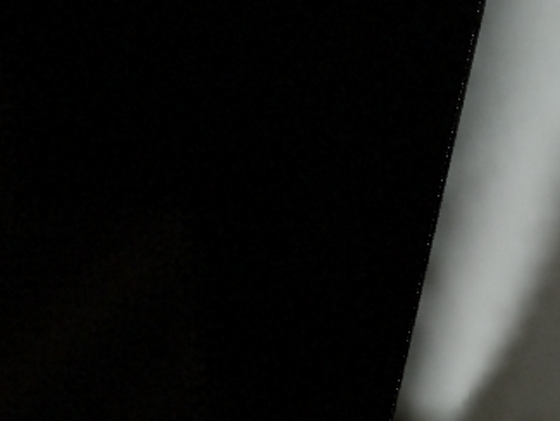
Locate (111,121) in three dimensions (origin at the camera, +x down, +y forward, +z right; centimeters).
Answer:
(-1.0, 9.8, -1.9)

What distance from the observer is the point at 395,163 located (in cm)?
10.6

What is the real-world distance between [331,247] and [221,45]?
0.03 m

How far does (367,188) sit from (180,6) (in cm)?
3.3

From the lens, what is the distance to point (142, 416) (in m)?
0.13

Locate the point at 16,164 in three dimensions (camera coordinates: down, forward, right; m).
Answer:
(-0.005, 0.101, -0.031)

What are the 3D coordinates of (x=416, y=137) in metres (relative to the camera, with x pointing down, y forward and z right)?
(-0.009, 0.104, 0.016)

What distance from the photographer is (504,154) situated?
0.368ft

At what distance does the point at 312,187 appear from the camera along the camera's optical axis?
107 mm

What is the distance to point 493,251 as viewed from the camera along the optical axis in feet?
0.40

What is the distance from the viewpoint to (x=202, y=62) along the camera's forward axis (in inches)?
3.74

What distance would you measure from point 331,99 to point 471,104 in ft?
0.06

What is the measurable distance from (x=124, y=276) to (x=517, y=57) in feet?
0.18

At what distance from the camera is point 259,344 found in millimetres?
122

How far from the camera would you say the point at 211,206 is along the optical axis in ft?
0.35

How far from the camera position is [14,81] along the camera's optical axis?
9.4 centimetres

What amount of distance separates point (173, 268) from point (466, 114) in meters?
0.04
